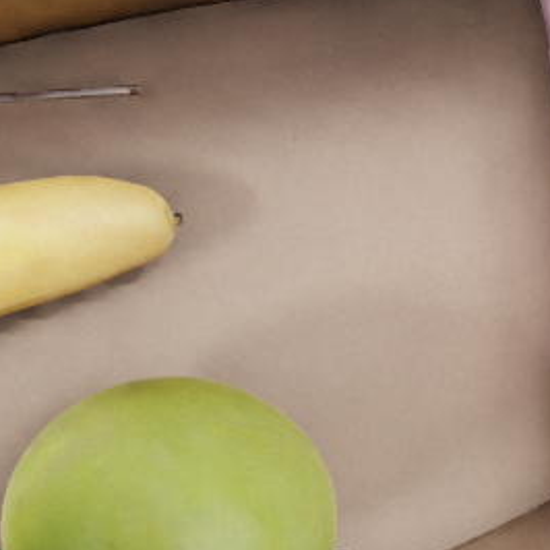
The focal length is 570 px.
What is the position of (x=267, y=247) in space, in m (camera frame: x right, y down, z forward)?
(-0.002, -0.008, 0.158)

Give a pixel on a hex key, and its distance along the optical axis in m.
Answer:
(77, 94), 0.134 m

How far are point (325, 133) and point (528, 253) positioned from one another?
83 mm

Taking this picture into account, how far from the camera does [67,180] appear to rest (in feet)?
0.393

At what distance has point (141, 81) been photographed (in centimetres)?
14.1

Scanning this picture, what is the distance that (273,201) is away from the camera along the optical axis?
0.511 ft

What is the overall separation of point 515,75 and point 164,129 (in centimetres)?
11.6

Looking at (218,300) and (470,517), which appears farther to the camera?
(470,517)

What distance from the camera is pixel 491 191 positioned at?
0.570 feet

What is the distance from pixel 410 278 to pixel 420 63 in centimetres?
6.4

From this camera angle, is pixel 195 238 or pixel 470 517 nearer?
pixel 195 238

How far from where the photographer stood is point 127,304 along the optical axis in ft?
0.494

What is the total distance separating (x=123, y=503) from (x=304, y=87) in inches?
4.54

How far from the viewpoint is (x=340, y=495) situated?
179 millimetres

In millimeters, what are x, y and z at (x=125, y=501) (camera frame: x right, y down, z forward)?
(-23, 38, 88)

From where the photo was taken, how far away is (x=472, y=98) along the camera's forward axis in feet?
0.548

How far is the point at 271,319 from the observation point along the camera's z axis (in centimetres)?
16.2
